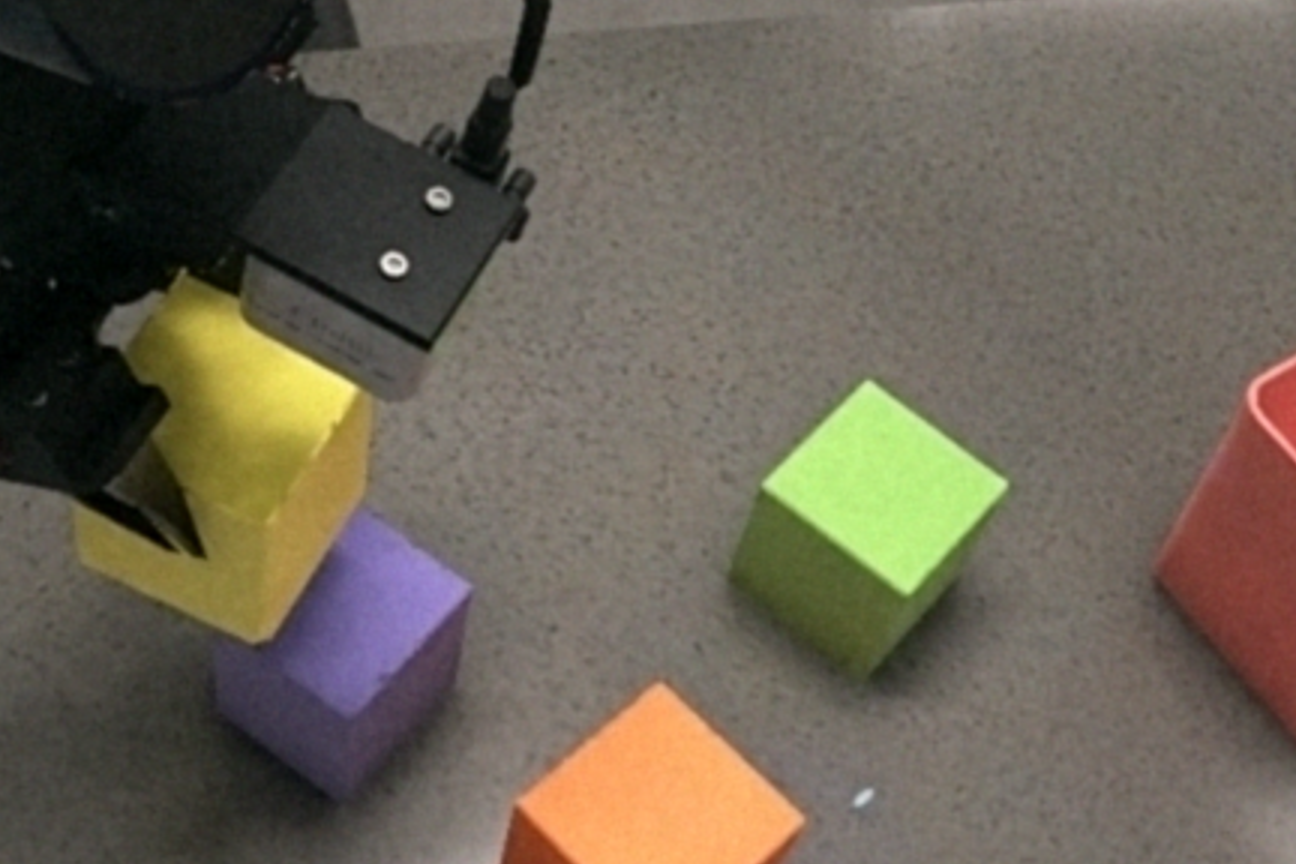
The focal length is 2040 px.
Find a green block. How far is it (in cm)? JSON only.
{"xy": [847, 595], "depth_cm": 61.8}
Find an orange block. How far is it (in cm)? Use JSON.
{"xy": [670, 814], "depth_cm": 55.0}
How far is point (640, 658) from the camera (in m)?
0.639
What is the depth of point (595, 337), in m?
0.699
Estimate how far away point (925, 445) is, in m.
0.626
